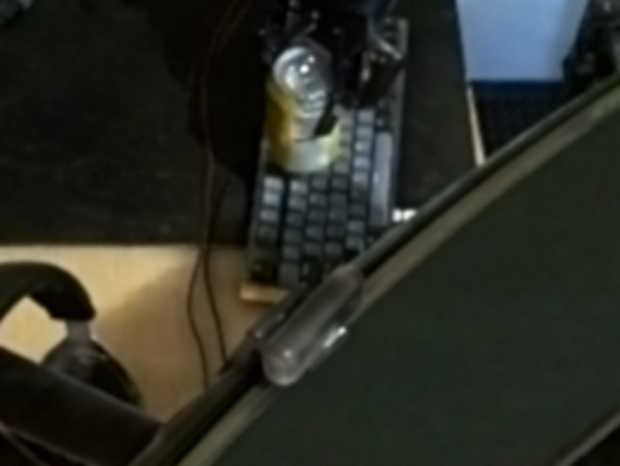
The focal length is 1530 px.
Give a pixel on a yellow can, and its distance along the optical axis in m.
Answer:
(294, 135), 1.346 m

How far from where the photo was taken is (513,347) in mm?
972

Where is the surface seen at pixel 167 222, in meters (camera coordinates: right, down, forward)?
(-0.134, -0.010, 1.448)

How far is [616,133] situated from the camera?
2.931 feet

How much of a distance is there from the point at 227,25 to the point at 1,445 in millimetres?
642

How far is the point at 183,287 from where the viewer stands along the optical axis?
1411mm

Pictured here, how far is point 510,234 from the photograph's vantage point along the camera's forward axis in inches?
34.28

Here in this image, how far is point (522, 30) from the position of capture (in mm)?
2481

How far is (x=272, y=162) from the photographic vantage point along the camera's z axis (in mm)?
1452

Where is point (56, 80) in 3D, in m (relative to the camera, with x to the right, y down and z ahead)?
(-0.253, -0.152, 1.543)

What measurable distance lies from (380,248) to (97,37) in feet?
2.806

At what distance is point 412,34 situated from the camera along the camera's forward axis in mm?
1612

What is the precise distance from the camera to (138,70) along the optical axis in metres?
1.557
